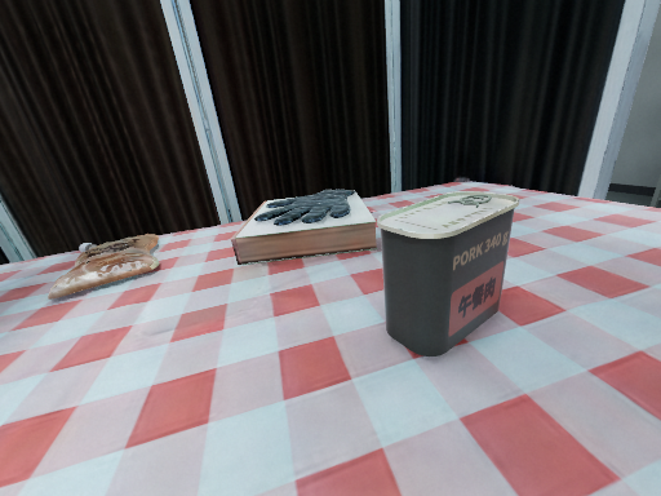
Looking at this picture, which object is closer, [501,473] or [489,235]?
[501,473]

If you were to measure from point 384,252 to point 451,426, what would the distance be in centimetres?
9.4

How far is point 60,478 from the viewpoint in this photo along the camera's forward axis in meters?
0.129

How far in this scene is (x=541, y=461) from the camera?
0.372ft

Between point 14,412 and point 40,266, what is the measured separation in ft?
1.187

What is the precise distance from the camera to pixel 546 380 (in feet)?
0.483

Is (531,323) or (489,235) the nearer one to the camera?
(489,235)

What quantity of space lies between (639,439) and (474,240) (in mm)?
106

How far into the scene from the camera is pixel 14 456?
14.2 cm

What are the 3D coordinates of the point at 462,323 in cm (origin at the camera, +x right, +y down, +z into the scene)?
(8.3, 4.7, 17.2)

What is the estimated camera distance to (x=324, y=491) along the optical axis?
0.112 meters

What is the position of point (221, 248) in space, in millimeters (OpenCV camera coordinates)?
(-160, 1, 401)

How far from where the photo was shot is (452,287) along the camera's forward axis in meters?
0.153

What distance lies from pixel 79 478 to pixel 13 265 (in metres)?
0.508

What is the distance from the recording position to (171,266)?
1.176 ft

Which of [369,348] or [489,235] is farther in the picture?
[369,348]

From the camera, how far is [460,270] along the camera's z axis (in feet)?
0.502
